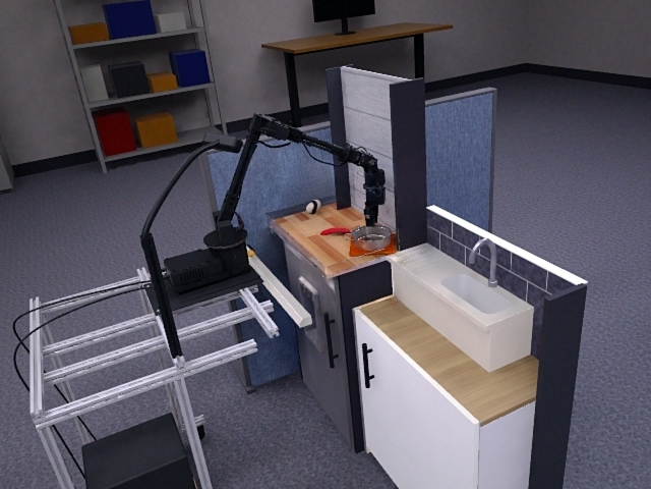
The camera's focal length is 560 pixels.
the depth at the white cabinet at pixel 420,432? Round it.
1.2 m or so.
Measure the round metal container at pixel 382,234 to point 583,220, straight line. Round it.
1.8 m
Is point 174,177 at a shallower depth than the round metal container at pixel 382,234?
yep
Need the closer of point 235,403 and point 96,306 to the camera.
Point 235,403 is closer.
Measure the white cabinet at pixel 420,432 to point 174,177, straight line. Round it.
Close to 0.8 m.
Give the depth of point 214,141 relative to the camera. Round it.
It's about 1.1 m away.
Point 613,304 vs point 306,471, which is nearer the lens?
Point 306,471 is nearer.
